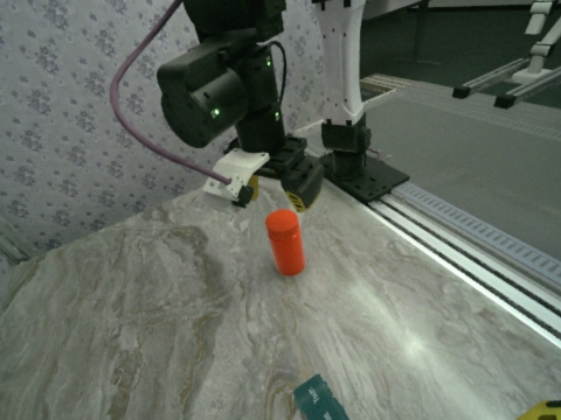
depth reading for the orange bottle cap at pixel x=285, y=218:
44.0 cm.
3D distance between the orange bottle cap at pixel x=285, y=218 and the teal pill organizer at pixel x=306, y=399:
23.2 cm.
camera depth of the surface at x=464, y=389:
34.1 cm.
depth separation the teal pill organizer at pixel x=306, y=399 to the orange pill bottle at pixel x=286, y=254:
12.3 cm.
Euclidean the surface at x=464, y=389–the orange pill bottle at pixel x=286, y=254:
26.4 cm.
